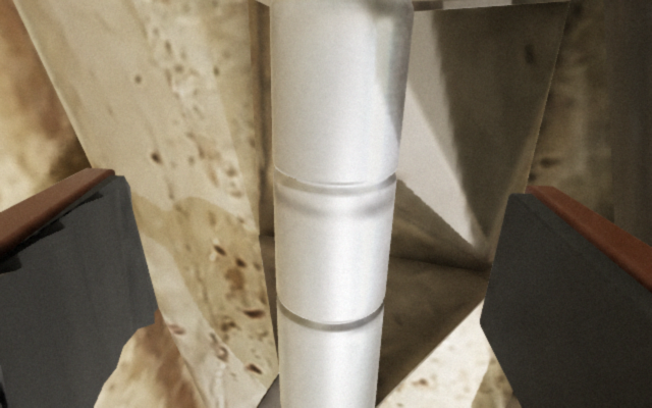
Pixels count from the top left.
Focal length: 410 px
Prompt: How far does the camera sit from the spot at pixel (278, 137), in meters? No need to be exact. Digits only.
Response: 0.08

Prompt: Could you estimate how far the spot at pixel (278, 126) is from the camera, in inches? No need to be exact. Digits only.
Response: 3

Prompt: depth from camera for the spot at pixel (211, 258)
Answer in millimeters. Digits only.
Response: 244

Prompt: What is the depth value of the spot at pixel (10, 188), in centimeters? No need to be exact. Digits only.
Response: 20

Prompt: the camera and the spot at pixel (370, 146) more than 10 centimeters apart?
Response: No

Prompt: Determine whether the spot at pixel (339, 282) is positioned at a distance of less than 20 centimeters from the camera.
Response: Yes

